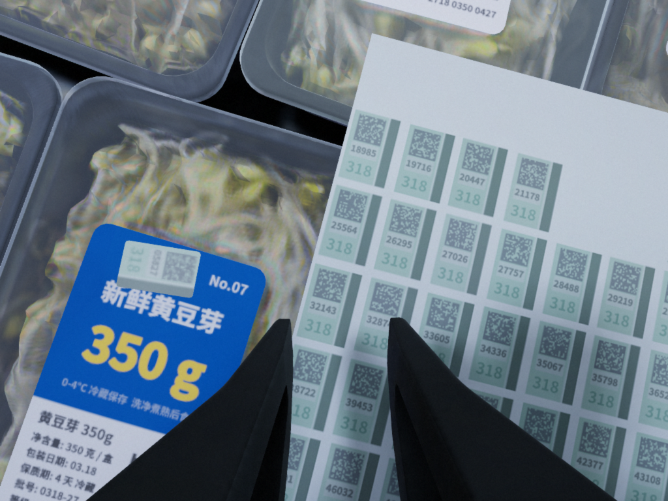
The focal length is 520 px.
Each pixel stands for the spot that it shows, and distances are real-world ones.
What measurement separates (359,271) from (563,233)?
0.233 feet

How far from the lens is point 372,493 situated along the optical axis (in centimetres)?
16.3

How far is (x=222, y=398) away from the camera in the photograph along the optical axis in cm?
7.8

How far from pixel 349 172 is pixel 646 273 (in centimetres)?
10.7

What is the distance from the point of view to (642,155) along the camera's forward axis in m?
0.180

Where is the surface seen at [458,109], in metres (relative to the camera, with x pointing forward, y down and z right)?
(0.178, -0.049, 0.043)

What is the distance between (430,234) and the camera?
173 millimetres

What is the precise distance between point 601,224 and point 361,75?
0.097 meters

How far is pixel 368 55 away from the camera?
17.9 cm

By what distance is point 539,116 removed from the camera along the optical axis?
0.589ft

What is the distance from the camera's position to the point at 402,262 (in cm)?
17.1

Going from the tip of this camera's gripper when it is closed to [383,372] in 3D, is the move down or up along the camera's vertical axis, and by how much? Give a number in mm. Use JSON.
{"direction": "down", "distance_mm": 19}

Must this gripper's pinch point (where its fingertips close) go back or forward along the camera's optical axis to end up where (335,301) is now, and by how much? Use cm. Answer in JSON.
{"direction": "forward", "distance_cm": 5.0}

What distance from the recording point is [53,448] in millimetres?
163

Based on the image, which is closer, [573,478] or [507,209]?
[573,478]

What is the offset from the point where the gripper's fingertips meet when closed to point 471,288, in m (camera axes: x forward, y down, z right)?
(0.052, -0.008, 0.044)

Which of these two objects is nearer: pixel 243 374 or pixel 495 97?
pixel 243 374

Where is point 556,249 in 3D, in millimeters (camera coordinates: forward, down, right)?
(174, 0, 75)

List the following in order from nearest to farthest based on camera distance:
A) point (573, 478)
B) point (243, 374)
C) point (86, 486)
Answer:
point (573, 478) < point (243, 374) < point (86, 486)

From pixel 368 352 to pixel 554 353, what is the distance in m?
0.062

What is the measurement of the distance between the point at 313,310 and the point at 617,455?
0.359 feet

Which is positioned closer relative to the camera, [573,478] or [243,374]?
[573,478]

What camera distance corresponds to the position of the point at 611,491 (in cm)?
16.6

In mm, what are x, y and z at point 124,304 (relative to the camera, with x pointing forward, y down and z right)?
(169, 18, -69)

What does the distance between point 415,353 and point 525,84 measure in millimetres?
127

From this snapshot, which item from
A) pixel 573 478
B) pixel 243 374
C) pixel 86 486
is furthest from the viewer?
pixel 86 486

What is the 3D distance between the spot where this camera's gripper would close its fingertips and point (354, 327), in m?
0.050
